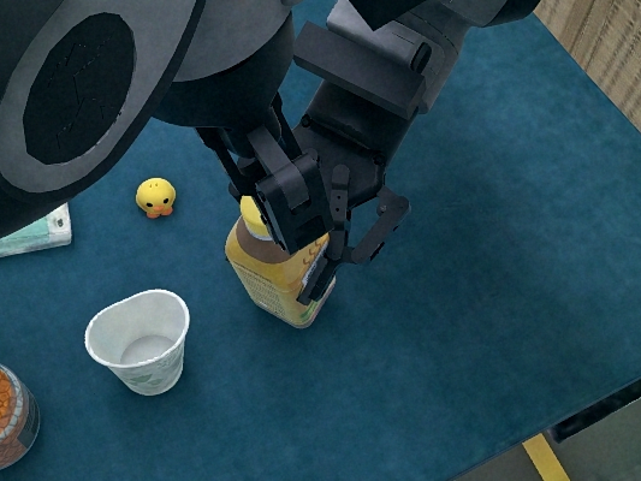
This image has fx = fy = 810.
<question>How far away from the viewer does point (213, 19) sit?
A. 14.7 cm
B. 8.9 cm
C. 39.9 cm
D. 24.3 cm</question>
<answer>D</answer>
<question>Point (391, 107) vs the yellow toy duck near (152, 193), which is nearer the lens?
A. point (391, 107)
B. the yellow toy duck near (152, 193)</question>
<answer>A</answer>
<question>From where the camera is, is point (263, 149) the more distant one compared to point (409, 105)?
A. No
B. Yes</question>
<answer>A</answer>
<question>Give me the depth of point (371, 95).
A. 79.0 cm
B. 53.7 cm</question>
<answer>B</answer>
<question>Point (338, 106) is how far from the camera?
A. 57.4 cm
B. 86.9 cm
C. 37.9 cm</question>
<answer>A</answer>
<question>How far does the camera sit from point (367, 166)?
A. 31.1 cm
B. 59.1 cm
C. 112.3 cm</question>
<answer>B</answer>
<question>How much is the distance from the yellow toy duck near (152, 193) to point (391, 107)?
A. 17.2 cm
B. 68.5 cm
C. 43.2 cm
D. 27.2 cm</question>
<answer>D</answer>
<question>Measure how far point (213, 19) and point (371, 95) are from each other.
A. 30.3 cm
B. 60.8 cm</question>
<answer>A</answer>
